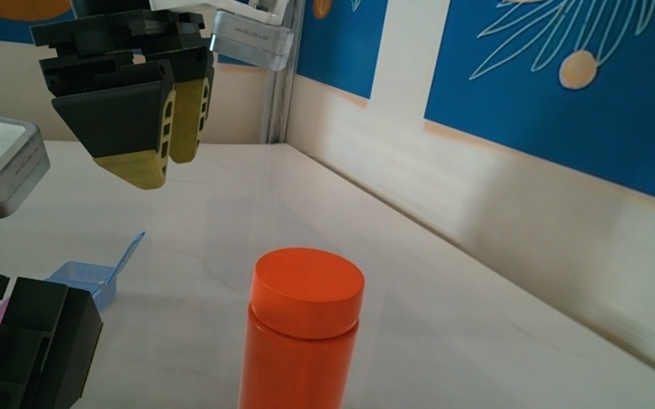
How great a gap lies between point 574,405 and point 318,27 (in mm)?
709

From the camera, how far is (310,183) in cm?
72.3

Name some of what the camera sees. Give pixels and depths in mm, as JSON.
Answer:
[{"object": "orange container", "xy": [308, 277], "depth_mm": 213}]

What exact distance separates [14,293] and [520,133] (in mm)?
467

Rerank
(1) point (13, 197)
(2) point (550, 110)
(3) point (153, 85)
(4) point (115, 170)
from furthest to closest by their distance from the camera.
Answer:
(2) point (550, 110)
(4) point (115, 170)
(3) point (153, 85)
(1) point (13, 197)

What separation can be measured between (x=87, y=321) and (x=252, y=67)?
2.506 feet

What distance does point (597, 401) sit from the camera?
0.341m

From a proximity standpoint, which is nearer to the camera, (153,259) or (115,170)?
(115,170)

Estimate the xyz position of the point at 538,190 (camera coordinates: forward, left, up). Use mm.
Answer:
(489, -217, 15)

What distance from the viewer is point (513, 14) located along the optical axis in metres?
0.504

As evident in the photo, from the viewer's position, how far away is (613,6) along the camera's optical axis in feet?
1.371

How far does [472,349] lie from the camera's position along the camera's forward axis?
0.377m

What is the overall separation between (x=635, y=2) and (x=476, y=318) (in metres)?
0.301

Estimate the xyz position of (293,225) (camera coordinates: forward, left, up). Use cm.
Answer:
(55.7, 4.0, -2.5)

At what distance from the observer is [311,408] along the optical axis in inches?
8.42

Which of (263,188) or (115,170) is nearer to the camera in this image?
(115,170)

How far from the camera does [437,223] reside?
2.022 ft

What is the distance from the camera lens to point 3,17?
698mm
